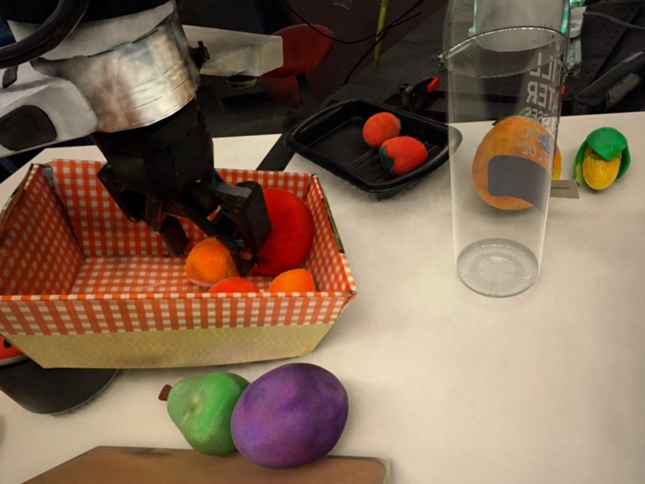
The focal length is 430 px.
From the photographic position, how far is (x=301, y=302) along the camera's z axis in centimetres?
32.3

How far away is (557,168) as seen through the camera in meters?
0.409

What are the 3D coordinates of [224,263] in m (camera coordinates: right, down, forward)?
(-0.090, 0.020, 0.399)

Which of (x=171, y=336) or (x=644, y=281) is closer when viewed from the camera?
(x=171, y=336)

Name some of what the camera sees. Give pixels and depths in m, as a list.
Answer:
- red toy fruit (380,123): 0.565 m
- clear water bottle (516,41): 0.234 m
- purple toy fruit (287,414): 0.281 m
- toy corn cob (608,165): 0.429 m

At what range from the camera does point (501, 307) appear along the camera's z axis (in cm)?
37.9

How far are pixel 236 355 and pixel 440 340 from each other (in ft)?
0.574

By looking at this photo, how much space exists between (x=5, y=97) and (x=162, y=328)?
0.576 ft

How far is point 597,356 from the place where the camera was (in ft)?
1.073

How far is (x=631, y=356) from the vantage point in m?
0.321

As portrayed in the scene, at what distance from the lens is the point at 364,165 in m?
0.589

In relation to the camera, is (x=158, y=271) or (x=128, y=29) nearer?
(x=128, y=29)

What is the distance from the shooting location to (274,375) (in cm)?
30.2

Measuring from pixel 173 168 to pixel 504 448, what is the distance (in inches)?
11.64

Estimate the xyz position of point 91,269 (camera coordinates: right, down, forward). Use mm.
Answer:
(-226, 27, 423)

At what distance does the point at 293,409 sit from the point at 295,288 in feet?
0.349

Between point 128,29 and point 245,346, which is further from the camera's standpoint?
point 245,346

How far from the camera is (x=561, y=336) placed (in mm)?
346
